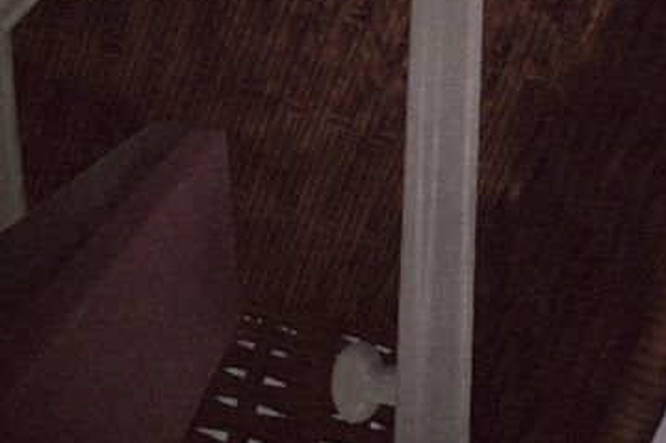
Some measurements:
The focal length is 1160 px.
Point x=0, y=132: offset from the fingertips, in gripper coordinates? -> 7.6 cm to the left; 1.2 cm down; 7.3 cm forward.
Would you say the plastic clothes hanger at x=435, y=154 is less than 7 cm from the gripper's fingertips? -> Yes.
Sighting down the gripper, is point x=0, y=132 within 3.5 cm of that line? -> No.
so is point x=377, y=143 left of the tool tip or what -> Yes.
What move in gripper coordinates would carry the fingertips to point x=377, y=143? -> 2.5 cm to the left; 4.1 cm down; 16.8 cm forward.
